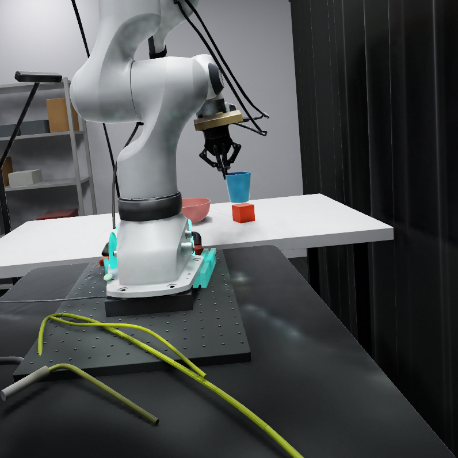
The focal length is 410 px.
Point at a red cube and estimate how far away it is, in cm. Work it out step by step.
Position in the image: (237, 209)
Endpoints: (232, 214), (254, 212)
Size in the image = √((254 − 232)² + (214 − 212)²) = 22 px
True size ≈ 7.4 cm
Distance from the camera = focal length × true size ÷ size in the image = 410 × 7.4 ÷ 22 = 137.9 cm
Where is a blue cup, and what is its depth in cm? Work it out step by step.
Position in the image: (237, 179)
Endpoints: (226, 187), (250, 187)
Size in the image = 250 − 226 = 24 px
True size ≈ 6.9 cm
Distance from the camera = focal length × true size ÷ size in the image = 410 × 6.9 ÷ 24 = 117.9 cm
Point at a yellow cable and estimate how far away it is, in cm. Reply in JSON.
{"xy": [186, 371], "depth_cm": 47.8}
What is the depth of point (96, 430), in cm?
42.3
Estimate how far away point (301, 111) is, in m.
2.67
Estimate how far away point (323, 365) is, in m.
0.50
